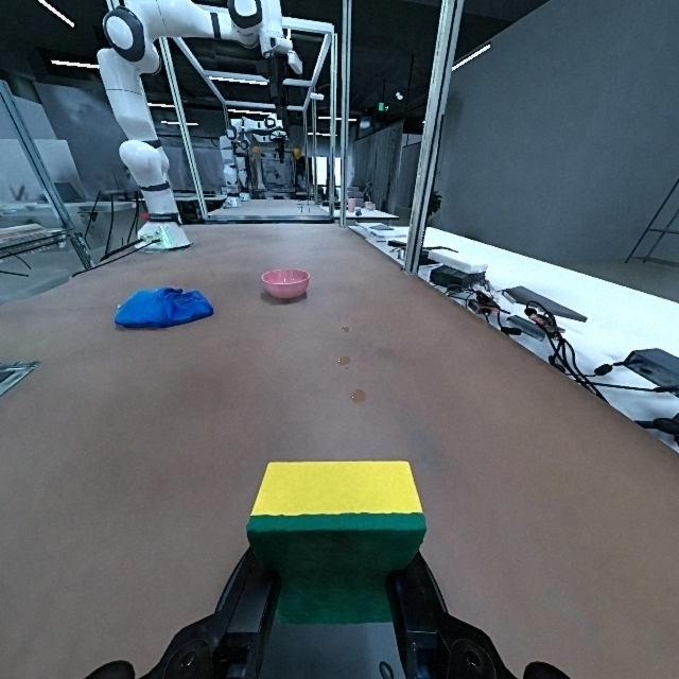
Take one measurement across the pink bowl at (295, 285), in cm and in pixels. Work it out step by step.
Actual span ≈ 12.3 cm
Edge pixels: (263, 283), (308, 283)
Span in the image = 308 − 263 = 45 px
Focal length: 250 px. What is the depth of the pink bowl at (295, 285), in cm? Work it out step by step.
Distance from the camera = focal length × actual span ÷ span in the image = 250 × 12.3 ÷ 45 = 68.3 cm
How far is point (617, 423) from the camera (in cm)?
35.9
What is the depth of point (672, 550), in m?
0.234
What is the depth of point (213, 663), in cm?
7.9
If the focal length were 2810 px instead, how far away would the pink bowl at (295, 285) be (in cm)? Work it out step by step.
Distance from the camera = focal length × actual span ÷ span in the image = 2810 × 12.3 ÷ 45 = 768.1 cm
